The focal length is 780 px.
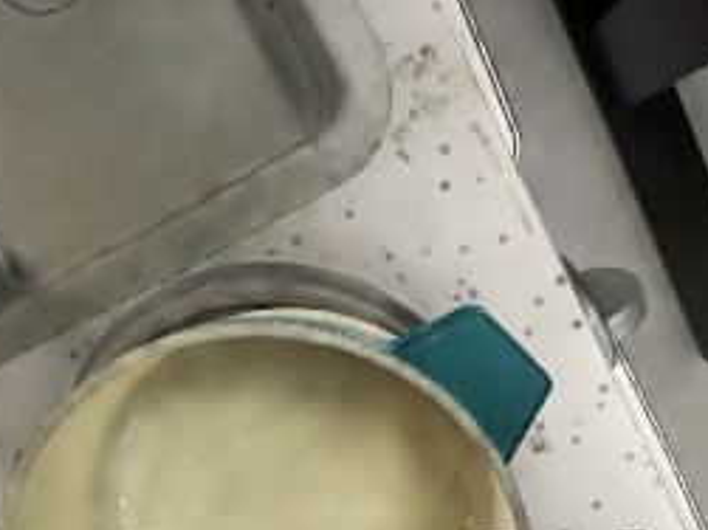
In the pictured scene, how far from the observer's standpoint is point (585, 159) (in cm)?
79.2

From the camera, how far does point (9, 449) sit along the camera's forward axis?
0.254 metres

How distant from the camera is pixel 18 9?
12.43 inches

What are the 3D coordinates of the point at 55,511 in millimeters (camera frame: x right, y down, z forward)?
(-75, 64, 197)

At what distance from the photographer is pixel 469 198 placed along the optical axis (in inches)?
9.46

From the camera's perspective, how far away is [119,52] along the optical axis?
0.314m

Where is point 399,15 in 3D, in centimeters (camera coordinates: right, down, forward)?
(1.5, -7.0, 23.9)

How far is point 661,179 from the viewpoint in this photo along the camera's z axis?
2.466 ft

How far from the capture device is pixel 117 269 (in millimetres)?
246

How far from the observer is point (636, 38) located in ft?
2.099

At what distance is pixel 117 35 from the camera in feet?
1.029
